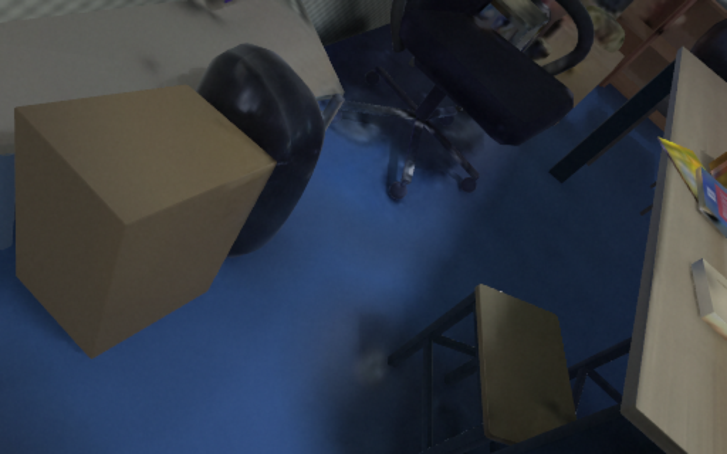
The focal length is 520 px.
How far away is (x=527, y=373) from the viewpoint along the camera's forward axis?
3.349 ft

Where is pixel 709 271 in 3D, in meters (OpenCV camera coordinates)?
(0.612, 0.079, 0.913)

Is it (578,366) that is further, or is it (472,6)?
(472,6)

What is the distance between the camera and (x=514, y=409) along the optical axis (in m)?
0.954

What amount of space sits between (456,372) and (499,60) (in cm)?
102.9

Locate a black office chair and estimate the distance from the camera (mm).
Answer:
(500, 104), 1524 mm

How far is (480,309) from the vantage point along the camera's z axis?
1062mm

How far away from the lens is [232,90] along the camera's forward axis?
86.5 cm

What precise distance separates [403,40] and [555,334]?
1.002 meters

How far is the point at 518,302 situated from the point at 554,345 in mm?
114

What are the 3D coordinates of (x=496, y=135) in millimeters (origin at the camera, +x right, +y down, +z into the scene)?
(399, -275, 1549)

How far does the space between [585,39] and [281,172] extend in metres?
1.265

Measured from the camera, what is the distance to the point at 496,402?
0.943m

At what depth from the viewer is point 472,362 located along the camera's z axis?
1.345 meters

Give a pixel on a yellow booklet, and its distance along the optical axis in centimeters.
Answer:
(679,158), 122.5 centimeters

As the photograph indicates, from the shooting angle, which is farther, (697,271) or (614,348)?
(614,348)

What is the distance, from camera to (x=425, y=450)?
3.489 feet

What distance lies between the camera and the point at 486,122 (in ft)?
5.087

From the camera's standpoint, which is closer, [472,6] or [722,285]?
[722,285]

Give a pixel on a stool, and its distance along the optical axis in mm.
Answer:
[507,380], 985 mm
